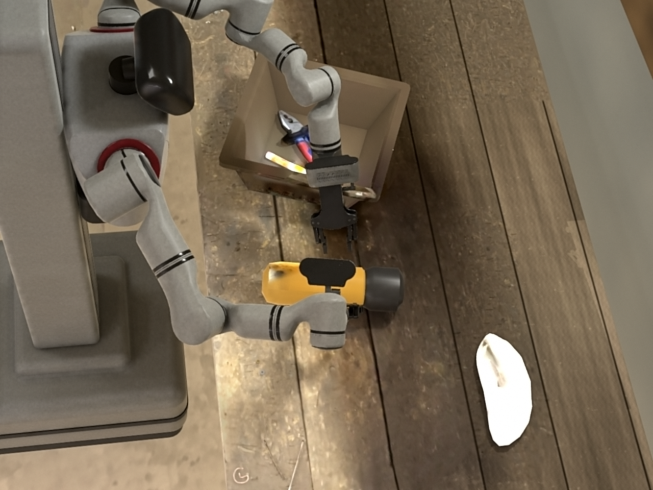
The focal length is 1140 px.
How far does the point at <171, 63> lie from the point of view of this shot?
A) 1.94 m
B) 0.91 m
A

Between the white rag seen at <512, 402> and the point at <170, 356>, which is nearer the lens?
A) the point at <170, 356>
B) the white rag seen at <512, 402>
B

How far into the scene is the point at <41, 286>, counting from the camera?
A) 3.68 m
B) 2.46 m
B

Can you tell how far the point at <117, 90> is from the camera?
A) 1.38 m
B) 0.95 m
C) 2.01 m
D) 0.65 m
C

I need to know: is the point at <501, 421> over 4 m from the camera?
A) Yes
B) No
B

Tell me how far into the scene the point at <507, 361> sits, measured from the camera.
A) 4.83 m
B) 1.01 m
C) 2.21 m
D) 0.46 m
C

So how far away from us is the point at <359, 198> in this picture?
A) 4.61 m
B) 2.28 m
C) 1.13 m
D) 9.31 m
B

